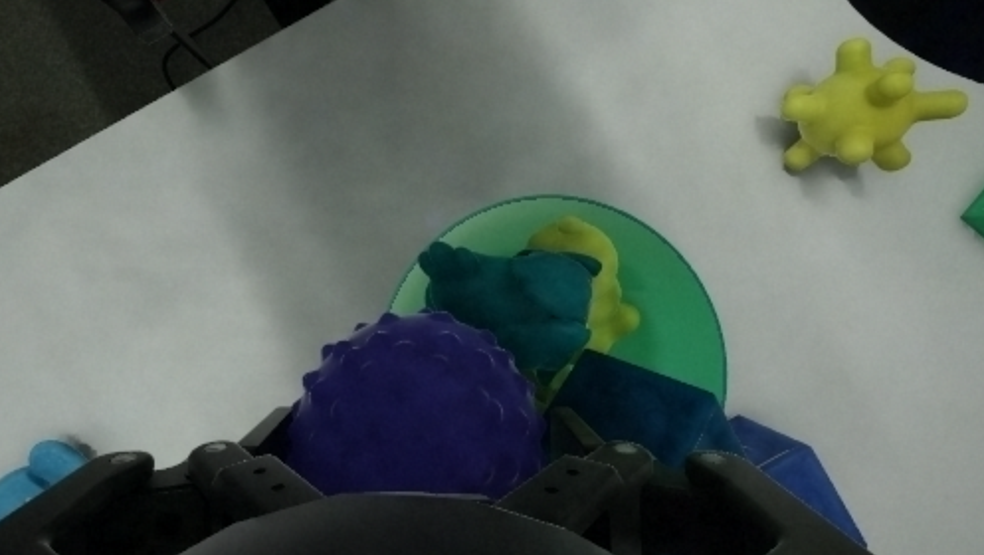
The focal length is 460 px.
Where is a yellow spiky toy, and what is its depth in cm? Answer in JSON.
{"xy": [846, 108], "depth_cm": 24.4}
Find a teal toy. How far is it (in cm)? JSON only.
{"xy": [547, 298], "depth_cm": 16.8}
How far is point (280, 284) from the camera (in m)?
0.29
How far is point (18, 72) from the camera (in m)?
0.96
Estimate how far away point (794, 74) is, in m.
0.29
